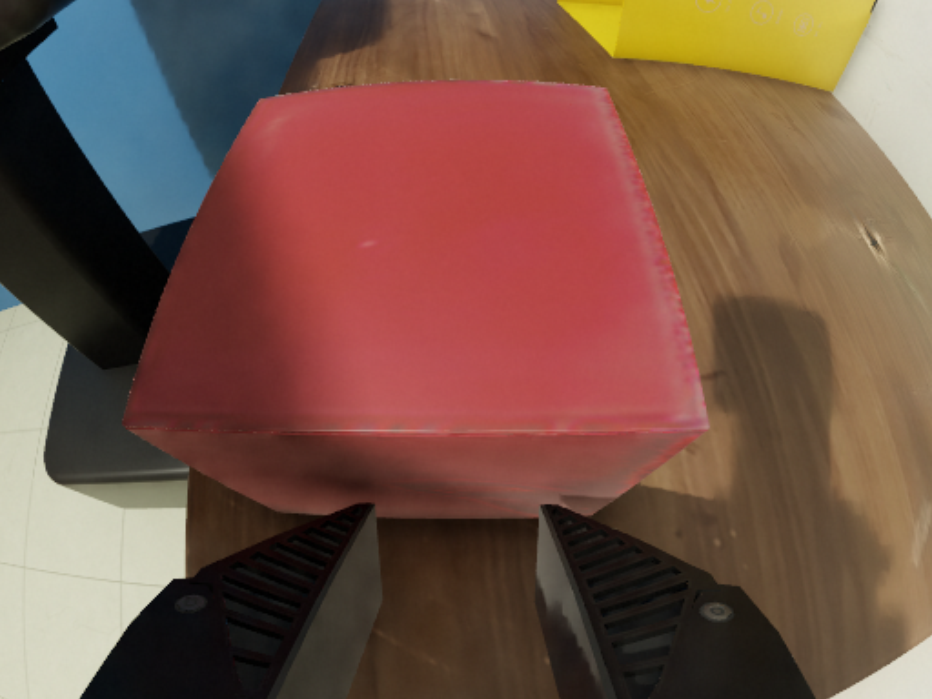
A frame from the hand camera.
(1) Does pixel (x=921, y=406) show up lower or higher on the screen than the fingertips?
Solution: Higher.
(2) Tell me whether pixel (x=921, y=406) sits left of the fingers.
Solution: No.
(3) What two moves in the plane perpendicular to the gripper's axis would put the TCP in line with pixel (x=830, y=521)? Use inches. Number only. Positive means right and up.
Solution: (+5.9, -0.8)
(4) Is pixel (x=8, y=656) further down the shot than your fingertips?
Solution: Yes.
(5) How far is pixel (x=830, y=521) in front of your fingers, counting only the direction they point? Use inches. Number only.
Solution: 1.4
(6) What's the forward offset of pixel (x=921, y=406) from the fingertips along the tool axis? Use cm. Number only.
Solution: 6.3
